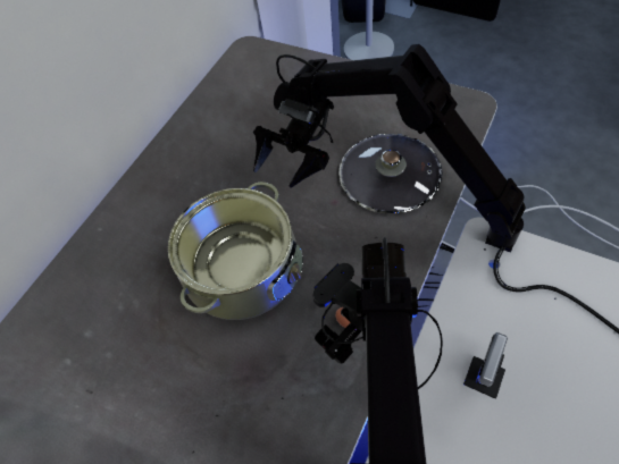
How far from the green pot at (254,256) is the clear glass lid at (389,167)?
36.7 cm
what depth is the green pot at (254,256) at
103.5 cm
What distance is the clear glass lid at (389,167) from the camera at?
112.5 cm
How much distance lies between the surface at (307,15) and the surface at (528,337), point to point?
145.8 cm
